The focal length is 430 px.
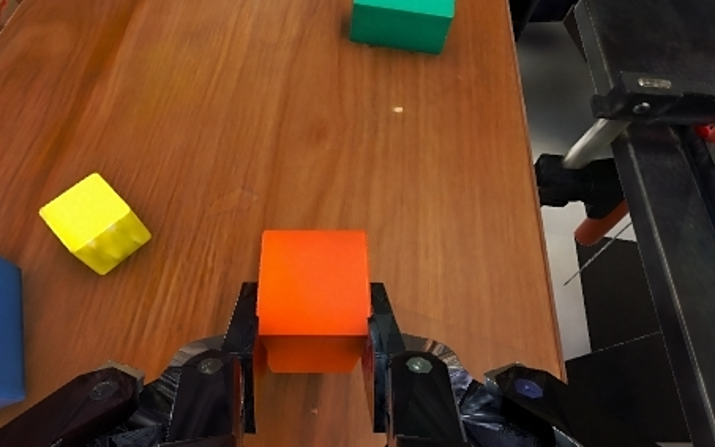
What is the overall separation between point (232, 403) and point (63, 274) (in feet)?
0.533

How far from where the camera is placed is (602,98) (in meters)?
0.287

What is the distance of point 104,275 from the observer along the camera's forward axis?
0.622 ft

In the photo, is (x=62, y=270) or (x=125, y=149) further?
(x=125, y=149)

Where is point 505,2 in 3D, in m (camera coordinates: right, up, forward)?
(0.102, 0.157, 0.304)

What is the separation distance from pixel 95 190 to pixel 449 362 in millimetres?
161

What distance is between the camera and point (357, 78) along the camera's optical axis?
10.21 inches

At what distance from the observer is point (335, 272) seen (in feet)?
0.375

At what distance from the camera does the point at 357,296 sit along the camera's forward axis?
0.367ft

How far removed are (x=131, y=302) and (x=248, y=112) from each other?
120 mm

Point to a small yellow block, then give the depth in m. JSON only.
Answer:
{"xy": [93, 240], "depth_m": 0.167}

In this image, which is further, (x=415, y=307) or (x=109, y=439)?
(x=415, y=307)

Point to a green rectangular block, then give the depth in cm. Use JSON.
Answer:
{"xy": [400, 8], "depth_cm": 24.7}

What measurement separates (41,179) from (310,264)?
7.20 inches

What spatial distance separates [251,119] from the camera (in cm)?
23.8

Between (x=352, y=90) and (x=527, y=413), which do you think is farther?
(x=352, y=90)

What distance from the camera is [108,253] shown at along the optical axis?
0.180m

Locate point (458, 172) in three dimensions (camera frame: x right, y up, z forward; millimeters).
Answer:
(52, 28, 236)

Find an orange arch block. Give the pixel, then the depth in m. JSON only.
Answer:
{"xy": [321, 332], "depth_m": 0.107}

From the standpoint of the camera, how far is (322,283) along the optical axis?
0.369 feet
